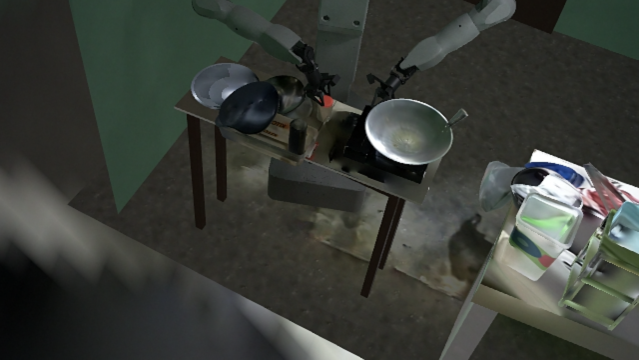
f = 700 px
Prompt: Between the silver wok near (402,137) and the green rack near (603,302), which is nearer the lens?
Response: The green rack.

Prompt: Let me know the depth of the spot at pixel (569,299).
Response: 2.39 metres.

Prompt: Depth to the translucent plastic container near (539,237), please.
Response: 2.30 metres.

Prompt: Compared with the spot at pixel (598,241), is the spot at pixel (462,18) closer to the camera? Answer yes or no.
Response: No.

Prompt: camera to the spot at pixel (331,7) distance pls
Response: 2.67 metres.

Prompt: Determine the distance from the translucent plastic container near (539,237) to the green rack near (603,302).
Response: 0.31 metres.

Prompt: Say whether the spot at pixel (391,79) is located less than 1.7 metres from the camera that shot this. Answer yes or no.
Response: No.

